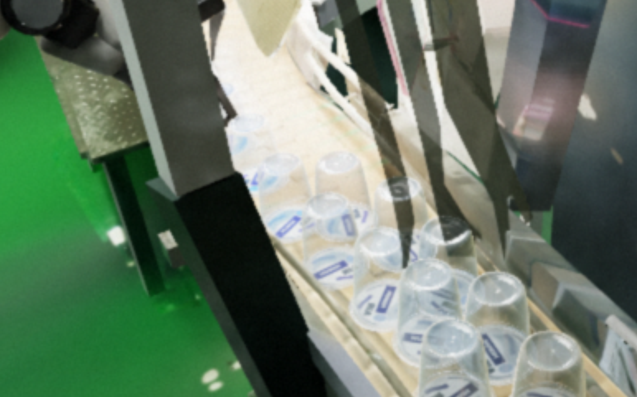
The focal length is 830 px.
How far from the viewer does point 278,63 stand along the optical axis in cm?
117.1

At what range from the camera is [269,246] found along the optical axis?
0.654 meters

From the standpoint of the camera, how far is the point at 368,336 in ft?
2.410

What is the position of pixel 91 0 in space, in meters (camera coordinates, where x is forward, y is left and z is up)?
(0.857, 0.227, 0.199)

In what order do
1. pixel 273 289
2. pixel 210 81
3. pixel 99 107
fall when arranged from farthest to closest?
pixel 99 107, pixel 273 289, pixel 210 81

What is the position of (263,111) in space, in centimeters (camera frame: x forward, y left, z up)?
(107.0, 7.0, 11.1)

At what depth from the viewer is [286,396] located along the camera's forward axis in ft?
2.461

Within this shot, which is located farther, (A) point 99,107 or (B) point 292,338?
(A) point 99,107

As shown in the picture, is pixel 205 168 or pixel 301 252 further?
pixel 301 252

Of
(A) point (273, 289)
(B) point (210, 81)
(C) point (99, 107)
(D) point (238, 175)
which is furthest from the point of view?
(C) point (99, 107)

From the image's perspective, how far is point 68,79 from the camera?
1.936 metres

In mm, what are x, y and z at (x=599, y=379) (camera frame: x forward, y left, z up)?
(663, -228, -148)

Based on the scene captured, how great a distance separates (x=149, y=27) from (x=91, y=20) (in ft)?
1.205

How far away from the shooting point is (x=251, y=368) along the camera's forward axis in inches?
28.64

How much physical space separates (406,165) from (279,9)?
0.213 metres

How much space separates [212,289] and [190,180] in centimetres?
10.8

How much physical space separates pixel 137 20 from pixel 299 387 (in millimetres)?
378

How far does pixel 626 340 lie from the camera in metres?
0.623

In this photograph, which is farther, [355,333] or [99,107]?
[99,107]

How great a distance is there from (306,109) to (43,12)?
14.16 inches

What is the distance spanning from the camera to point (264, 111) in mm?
1069

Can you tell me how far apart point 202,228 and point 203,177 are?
0.041 metres

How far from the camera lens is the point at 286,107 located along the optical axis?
1070 millimetres
